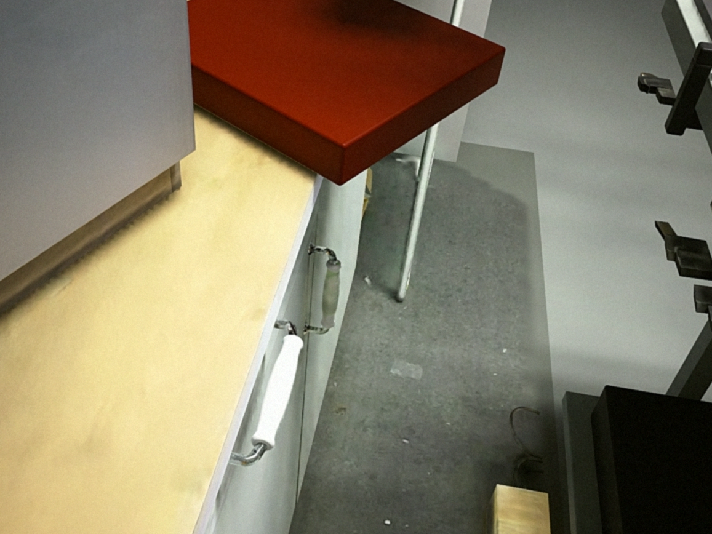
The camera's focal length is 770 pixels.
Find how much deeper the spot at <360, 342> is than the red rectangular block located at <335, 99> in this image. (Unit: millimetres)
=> 1049
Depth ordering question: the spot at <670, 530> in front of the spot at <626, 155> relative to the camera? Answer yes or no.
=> Yes.
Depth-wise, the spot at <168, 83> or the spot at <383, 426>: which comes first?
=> spot at <168, 83>
